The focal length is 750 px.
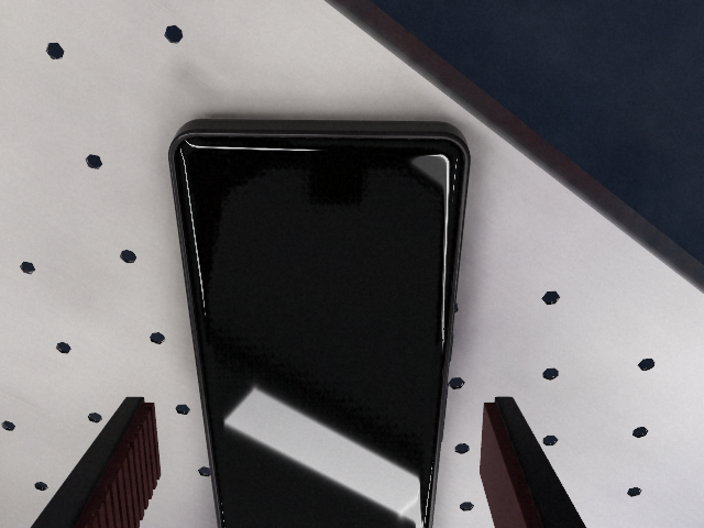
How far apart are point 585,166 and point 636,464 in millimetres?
787

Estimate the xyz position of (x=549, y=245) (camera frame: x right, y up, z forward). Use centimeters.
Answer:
(5.3, 0.5, 20.0)

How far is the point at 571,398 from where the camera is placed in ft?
0.752

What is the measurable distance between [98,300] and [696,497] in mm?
205

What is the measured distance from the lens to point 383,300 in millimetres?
197

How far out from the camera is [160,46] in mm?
171

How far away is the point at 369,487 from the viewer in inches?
9.29

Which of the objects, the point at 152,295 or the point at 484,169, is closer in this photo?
the point at 484,169

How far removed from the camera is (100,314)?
21.3 cm

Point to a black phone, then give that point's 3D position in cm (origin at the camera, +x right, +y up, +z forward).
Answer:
(327,283), at (-0.6, -0.5, 19.4)

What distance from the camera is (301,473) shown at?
0.763 ft

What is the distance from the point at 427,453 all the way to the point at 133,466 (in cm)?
9.4

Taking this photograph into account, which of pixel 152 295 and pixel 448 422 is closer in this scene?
pixel 152 295

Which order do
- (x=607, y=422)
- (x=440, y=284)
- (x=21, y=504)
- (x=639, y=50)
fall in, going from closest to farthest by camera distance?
(x=440, y=284) → (x=607, y=422) → (x=21, y=504) → (x=639, y=50)

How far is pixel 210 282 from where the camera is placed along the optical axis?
0.194 m

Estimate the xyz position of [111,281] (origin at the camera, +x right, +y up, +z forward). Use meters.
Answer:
(-0.066, -0.005, 0.206)

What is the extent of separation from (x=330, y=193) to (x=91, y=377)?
10.0 centimetres

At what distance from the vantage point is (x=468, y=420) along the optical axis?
0.234 m
